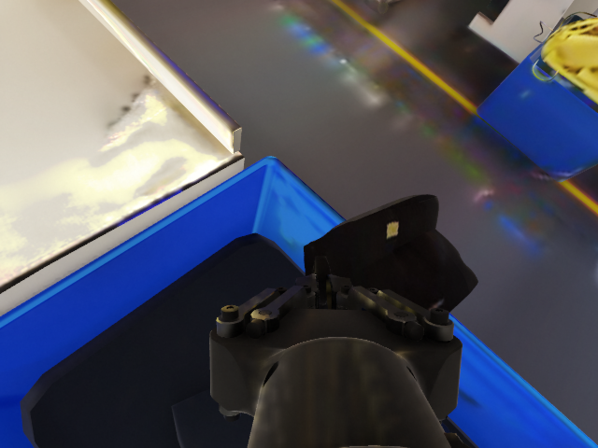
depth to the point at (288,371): 8.0 centimeters.
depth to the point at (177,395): 35.4 centimeters.
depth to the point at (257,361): 10.0 centimeters.
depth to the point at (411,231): 35.9 centimeters.
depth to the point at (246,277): 42.7 centimeters.
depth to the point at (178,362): 36.8 centimeters.
